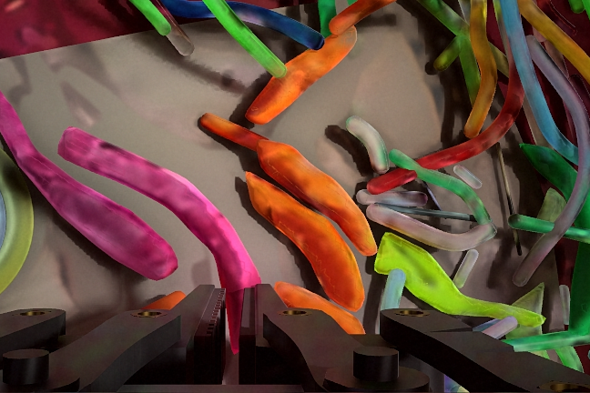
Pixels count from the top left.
The left/right gap between the gripper fingers and the orange strip near 298,171 measures 22mm right.
The left/right gap between the gripper fingers and the lime green strip near 443,299 measures 82mm right.
The forward distance from the fingertips along the gripper's pointing direction to the lime green strip near 443,299 is 84mm.
In the gripper's forward direction, the gap from the tips to the orange strip near 298,171 measures 60mm.
The TCP, moving up or down in the tool frame to center on the orange strip near 298,171, needs to go 46mm up.
